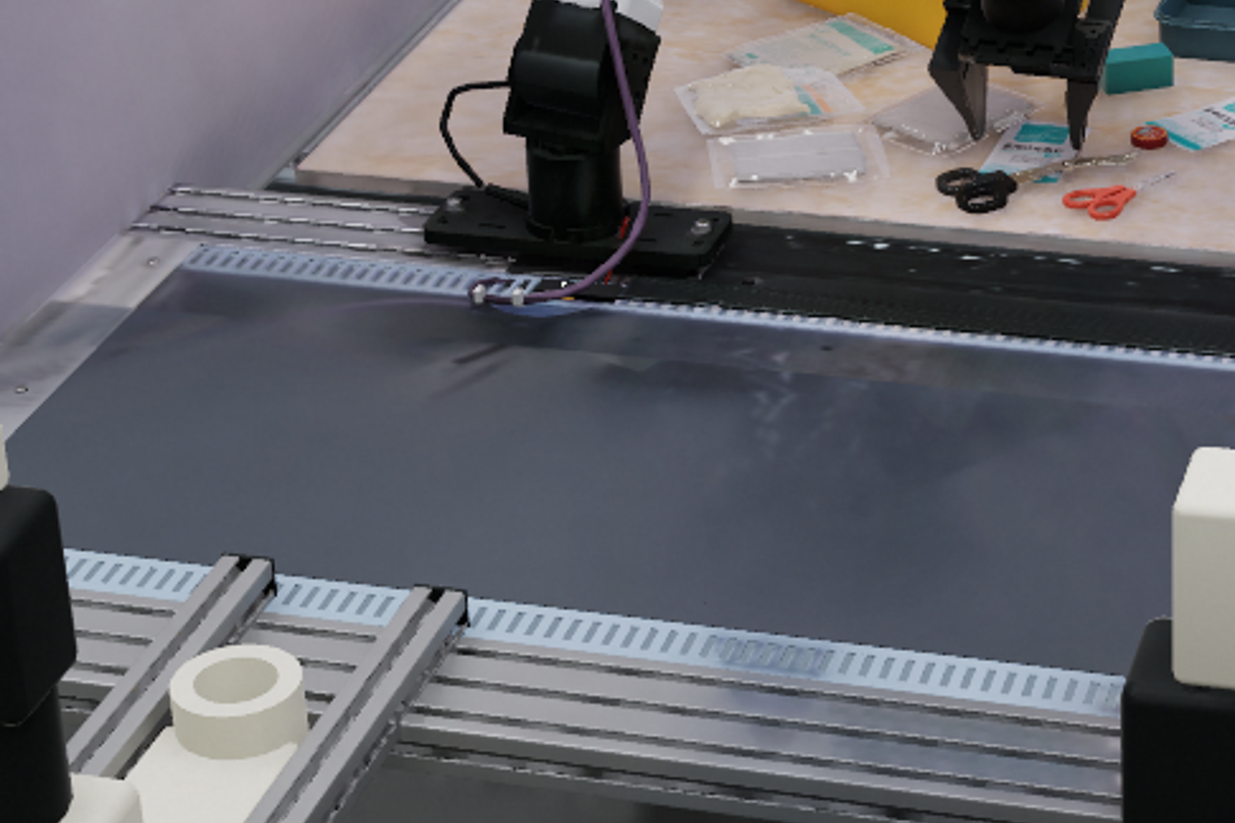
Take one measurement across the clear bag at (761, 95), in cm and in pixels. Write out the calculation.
Physical size ≈ 11.7 cm
Opposite edges: (683, 106), (843, 85)
Apparent size = sqrt((843 - 683)^2 + (106 - 85)^2) = 161 px
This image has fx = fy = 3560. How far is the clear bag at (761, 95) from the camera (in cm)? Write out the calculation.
Distance from the camera = focal length * physical size / apparent size = 3560 * 11.7 / 161 = 258.7 cm
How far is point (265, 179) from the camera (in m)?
2.618
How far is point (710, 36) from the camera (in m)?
2.720
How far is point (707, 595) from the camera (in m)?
1.958
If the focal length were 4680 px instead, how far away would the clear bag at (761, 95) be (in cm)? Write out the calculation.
Distance from the camera = focal length * physical size / apparent size = 4680 * 11.7 / 161 = 340.1 cm
